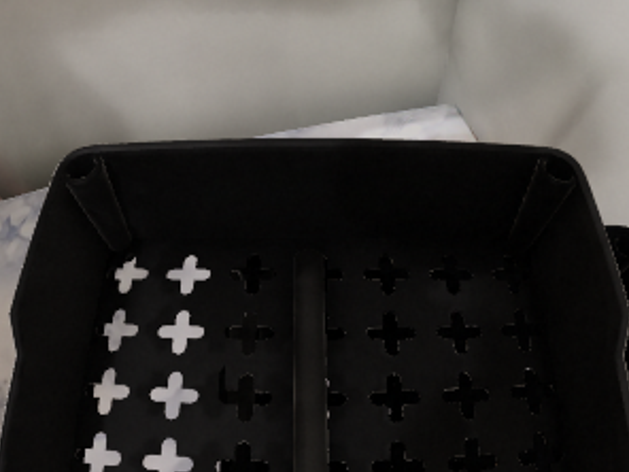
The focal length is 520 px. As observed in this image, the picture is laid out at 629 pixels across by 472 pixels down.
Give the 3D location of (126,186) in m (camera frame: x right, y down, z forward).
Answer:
(-0.074, -0.020, 0.197)

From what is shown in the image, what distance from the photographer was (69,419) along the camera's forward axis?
0.560 ft

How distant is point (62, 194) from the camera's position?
176 mm

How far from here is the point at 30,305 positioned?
0.498ft

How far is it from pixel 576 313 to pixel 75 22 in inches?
14.34

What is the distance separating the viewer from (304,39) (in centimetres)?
40.9

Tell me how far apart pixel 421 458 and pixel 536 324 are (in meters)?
0.075

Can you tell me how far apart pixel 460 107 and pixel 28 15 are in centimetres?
37.3

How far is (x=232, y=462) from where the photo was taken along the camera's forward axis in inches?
7.25

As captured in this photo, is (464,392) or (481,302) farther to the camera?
(464,392)

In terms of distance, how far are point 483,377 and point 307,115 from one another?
1.134 feet

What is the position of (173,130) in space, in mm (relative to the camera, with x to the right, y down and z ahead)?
(-126, -95, 449)

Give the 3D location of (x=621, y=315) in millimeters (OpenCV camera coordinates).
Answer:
(98, 24, 144)

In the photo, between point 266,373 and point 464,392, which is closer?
point 266,373

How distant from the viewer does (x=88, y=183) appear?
0.583ft

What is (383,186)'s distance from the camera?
198 millimetres

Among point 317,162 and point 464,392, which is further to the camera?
point 464,392

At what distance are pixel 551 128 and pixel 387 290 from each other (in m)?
0.177

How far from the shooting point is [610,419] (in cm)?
14.3

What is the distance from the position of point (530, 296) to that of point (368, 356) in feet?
0.246

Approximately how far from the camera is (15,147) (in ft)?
1.321
